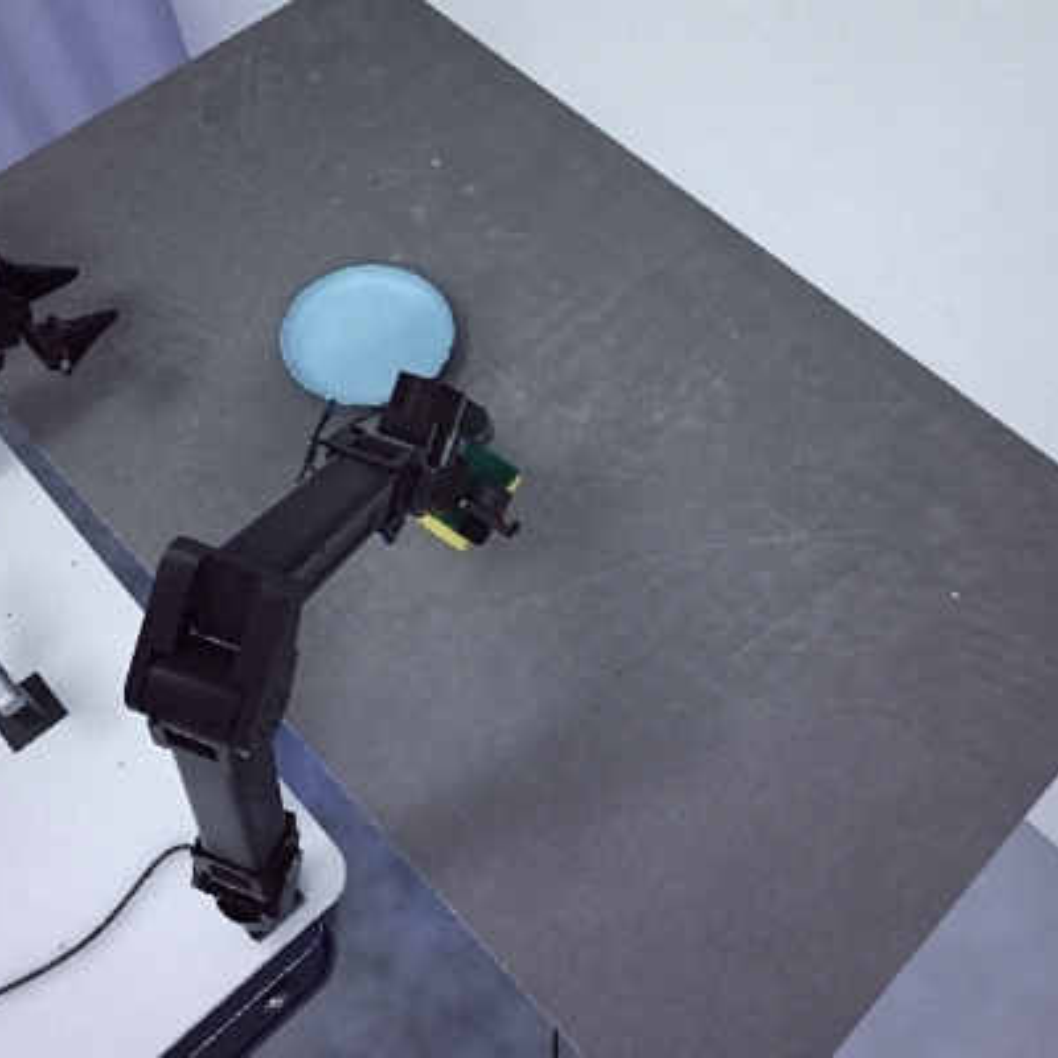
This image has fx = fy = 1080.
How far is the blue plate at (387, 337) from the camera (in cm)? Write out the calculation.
Real span ≈ 19.8 cm
Edge pixels: (294, 376), (438, 291)
Span in the image = √((438 - 294)² + (376 - 291)²) = 167 px
Depth = focal length × real span / span in the image = 1080 × 19.8 / 167 = 128.0 cm
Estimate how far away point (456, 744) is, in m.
1.047
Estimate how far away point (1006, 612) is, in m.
1.117
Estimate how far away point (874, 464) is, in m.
1.196
